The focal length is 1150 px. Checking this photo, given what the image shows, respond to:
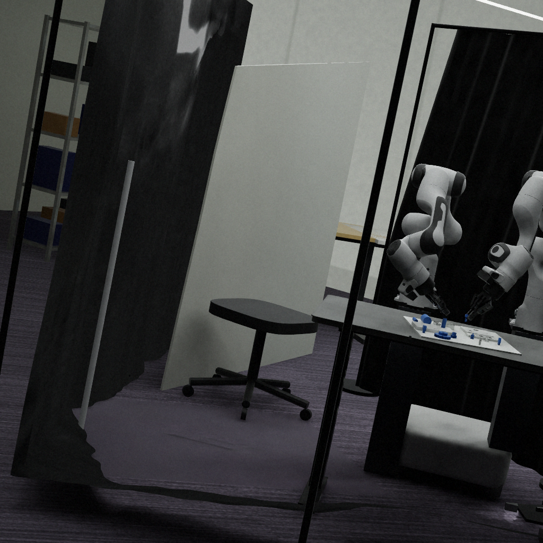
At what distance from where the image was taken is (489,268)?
4.423m

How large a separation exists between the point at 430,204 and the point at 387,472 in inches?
50.21

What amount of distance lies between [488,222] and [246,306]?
1.292 metres

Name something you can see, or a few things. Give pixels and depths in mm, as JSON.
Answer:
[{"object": "stool", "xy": [227, 309], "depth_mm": 5543}]

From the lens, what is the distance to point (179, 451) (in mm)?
4790

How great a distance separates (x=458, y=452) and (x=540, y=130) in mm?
1681

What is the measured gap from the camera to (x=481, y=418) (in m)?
5.778

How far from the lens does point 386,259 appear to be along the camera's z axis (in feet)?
20.995

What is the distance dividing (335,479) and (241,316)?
1.024 meters

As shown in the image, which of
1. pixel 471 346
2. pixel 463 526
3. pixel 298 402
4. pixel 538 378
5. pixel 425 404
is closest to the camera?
pixel 471 346

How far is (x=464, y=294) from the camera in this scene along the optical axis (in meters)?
5.915

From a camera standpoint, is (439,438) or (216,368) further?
(216,368)

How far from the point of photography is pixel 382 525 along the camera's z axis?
14.369 ft

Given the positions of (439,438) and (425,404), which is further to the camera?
(425,404)

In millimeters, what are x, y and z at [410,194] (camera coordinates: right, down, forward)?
(757, -419, 6275)

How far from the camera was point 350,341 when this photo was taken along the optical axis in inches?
176.58

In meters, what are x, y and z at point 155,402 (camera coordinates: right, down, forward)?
(-0.548, 0.618, 5.456)

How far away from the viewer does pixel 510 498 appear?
504.0 centimetres
